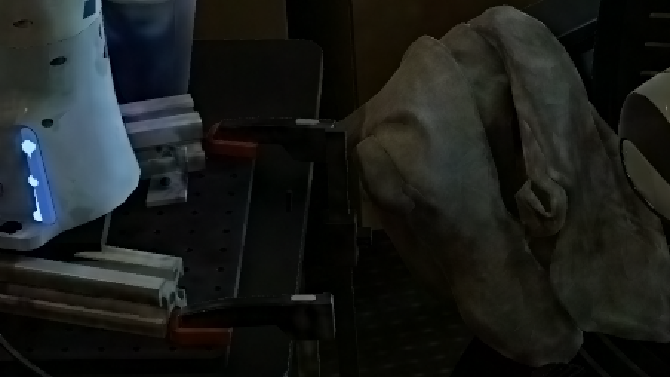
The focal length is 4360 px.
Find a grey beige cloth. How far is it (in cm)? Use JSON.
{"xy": [439, 155], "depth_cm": 338.5}
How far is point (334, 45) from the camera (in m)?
4.472
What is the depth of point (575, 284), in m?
3.471
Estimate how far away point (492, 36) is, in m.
3.422
